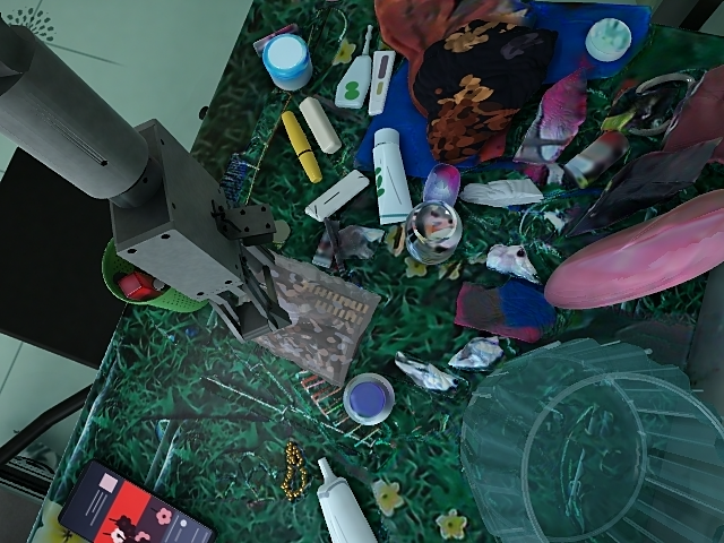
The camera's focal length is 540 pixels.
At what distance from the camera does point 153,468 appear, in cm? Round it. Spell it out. Fifty-nine centimetres
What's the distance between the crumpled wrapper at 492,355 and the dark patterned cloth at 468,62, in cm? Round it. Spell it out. Thirty-three centimetres
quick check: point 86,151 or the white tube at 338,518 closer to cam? Point 86,151
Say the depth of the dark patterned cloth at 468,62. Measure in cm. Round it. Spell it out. Sixty centimetres
